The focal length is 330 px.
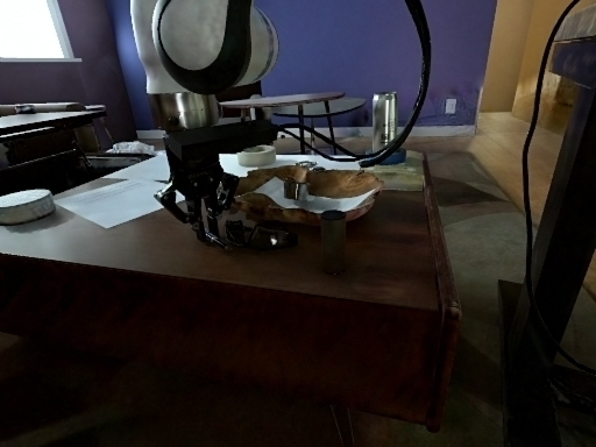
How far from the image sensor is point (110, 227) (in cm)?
62.6

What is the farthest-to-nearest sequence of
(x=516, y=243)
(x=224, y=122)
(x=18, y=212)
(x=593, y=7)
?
(x=224, y=122) > (x=516, y=243) > (x=18, y=212) > (x=593, y=7)

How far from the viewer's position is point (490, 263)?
3.811ft

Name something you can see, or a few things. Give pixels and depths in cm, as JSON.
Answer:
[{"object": "white round container", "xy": [32, 214], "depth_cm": 66.7}, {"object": "brown irregular bowl", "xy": [324, 178], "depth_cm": 70.0}, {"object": "white printed paper sheet", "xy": [107, 208], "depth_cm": 71.3}, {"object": "cylindrical container", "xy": [338, 243], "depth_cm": 42.3}, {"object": "dark glasses", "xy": [265, 238], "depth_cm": 50.6}]

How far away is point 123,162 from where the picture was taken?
1223 mm

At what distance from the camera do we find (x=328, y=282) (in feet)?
1.409

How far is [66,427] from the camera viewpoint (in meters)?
0.702

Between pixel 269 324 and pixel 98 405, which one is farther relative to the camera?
pixel 98 405

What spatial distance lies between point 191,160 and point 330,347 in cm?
29.7

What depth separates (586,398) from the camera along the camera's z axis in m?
0.579

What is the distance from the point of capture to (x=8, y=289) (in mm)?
591

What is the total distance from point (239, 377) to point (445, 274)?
340mm

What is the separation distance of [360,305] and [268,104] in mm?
1250

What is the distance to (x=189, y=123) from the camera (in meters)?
0.441

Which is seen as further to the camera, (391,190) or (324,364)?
(391,190)

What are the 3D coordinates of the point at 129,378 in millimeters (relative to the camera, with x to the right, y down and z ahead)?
(-405, 374, 806)

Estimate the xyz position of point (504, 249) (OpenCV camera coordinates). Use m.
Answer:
(0.765, 0.097, 1.239)

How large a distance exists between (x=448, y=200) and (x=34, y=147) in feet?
6.381
